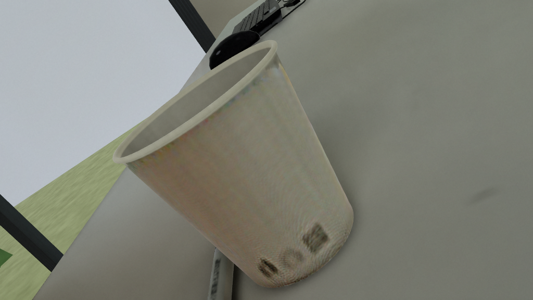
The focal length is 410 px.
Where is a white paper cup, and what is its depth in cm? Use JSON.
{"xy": [221, 167], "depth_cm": 12.3}
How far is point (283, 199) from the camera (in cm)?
13.3
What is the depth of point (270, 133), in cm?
12.7
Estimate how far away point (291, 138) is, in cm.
13.3
